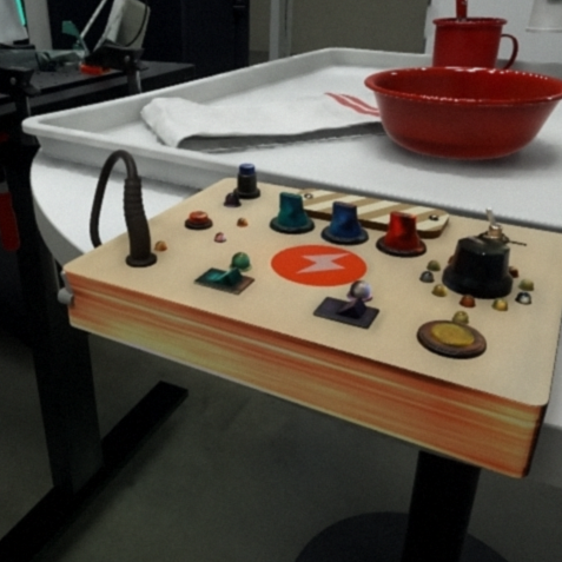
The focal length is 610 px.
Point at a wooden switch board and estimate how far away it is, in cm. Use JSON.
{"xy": [290, 283], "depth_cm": 25.3}
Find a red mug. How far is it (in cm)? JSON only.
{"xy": [482, 52], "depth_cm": 77.8}
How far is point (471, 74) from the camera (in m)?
0.572
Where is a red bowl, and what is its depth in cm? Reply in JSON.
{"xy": [427, 107], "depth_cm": 46.3}
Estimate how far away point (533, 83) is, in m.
0.533
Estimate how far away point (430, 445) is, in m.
0.205
